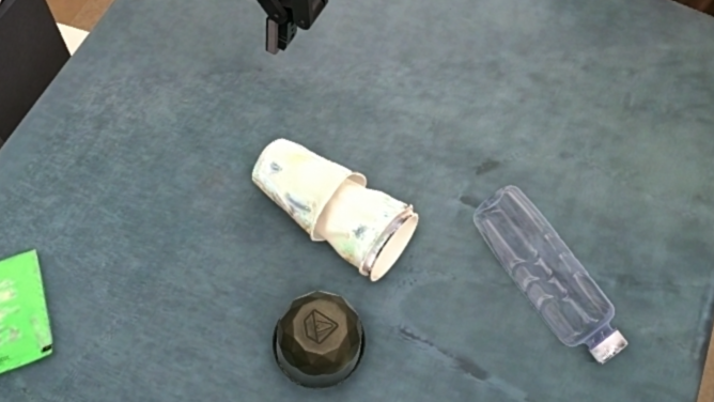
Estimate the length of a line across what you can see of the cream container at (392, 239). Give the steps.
Actual span ≈ 7.2 cm
Opposite edges: (368, 277), (412, 211)
Span in pixels = sqrt((412 - 368)^2 + (277 - 211)^2) = 79 px
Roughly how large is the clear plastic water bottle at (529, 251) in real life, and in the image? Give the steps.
Actual span ≈ 16.3 cm
Opposite edges: (488, 197), (600, 342)
Span in pixels = sqrt((600 - 488)^2 + (342 - 197)^2) = 183 px
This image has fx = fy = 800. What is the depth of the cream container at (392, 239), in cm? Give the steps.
Distance = focal length * actual span / span in pixels = 800 * 7.2 / 79 = 72.9 cm
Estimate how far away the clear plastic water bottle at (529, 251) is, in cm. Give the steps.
Distance = focal length * actual span / span in pixels = 800 * 16.3 / 183 = 71.3 cm
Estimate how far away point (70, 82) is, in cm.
82.9
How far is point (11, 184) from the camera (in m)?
0.773
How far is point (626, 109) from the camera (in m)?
0.882
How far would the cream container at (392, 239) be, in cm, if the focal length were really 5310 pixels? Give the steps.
Distance = focal length * actual span / span in pixels = 5310 * 7.2 / 79 = 483.9 cm
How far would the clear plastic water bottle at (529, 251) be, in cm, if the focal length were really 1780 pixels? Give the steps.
Distance = focal length * actual span / span in pixels = 1780 * 16.3 / 183 = 158.5 cm
